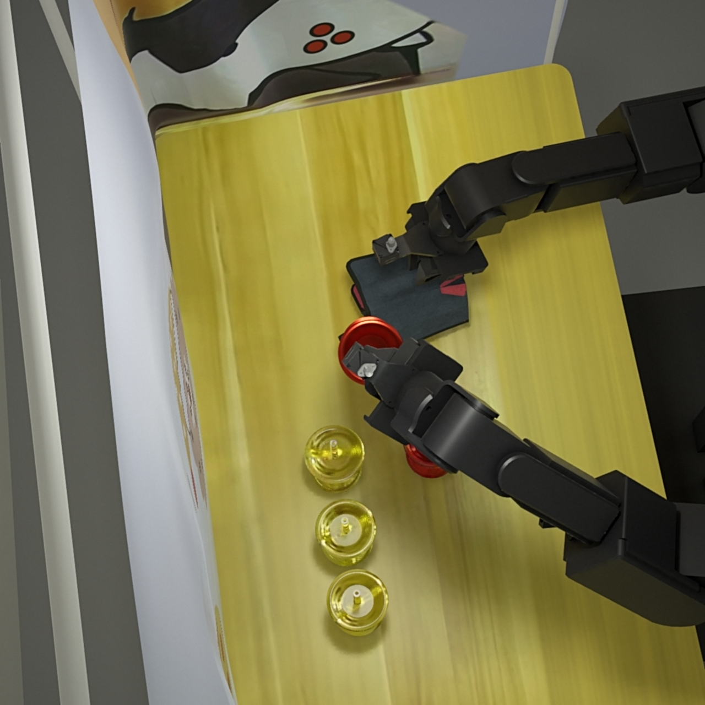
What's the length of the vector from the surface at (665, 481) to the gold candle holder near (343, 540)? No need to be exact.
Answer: About 0.8 metres
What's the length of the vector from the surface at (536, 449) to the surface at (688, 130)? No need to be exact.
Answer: About 0.5 metres
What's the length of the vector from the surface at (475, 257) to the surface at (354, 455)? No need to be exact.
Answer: About 0.3 metres
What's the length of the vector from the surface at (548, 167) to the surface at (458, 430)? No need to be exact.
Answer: About 0.4 metres
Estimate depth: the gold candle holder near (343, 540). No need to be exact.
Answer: About 1.8 metres
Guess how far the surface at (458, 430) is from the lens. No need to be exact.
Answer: About 1.4 metres
